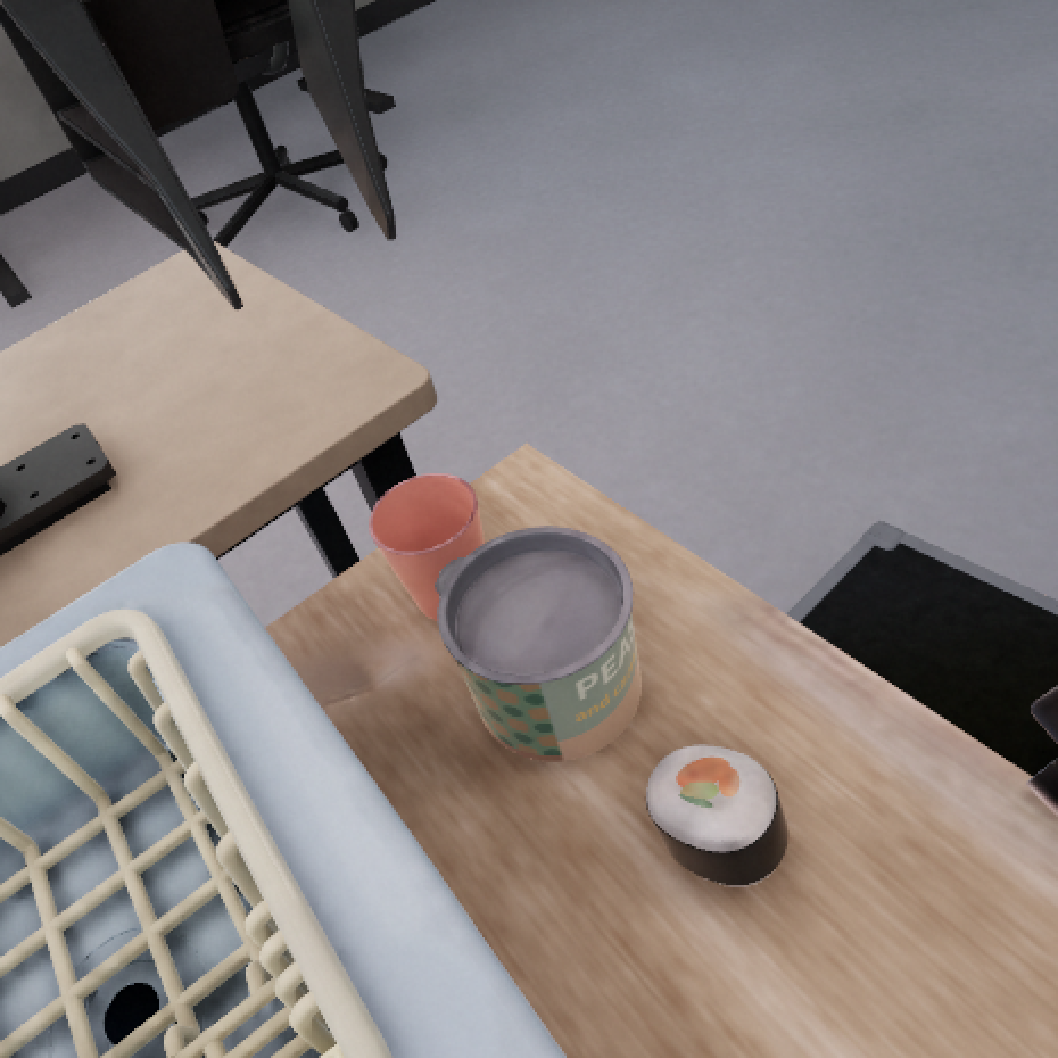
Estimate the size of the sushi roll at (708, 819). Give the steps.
Real size ≈ 3.7 cm
Endpoints: (664, 842), (775, 787)
Size in pixels = √((775 − 664)² + (842 − 787)²) = 124 px
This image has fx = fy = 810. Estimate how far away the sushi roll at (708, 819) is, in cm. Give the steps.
Depth = focal length × real size ÷ size in pixels = 810 × 3.7 ÷ 124 = 24.2 cm
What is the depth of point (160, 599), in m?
0.27
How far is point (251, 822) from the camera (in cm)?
20.0
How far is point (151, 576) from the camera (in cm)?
28.3
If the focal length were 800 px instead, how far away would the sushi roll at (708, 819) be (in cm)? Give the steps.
Depth = focal length × real size ÷ size in pixels = 800 × 3.7 ÷ 124 = 23.9 cm
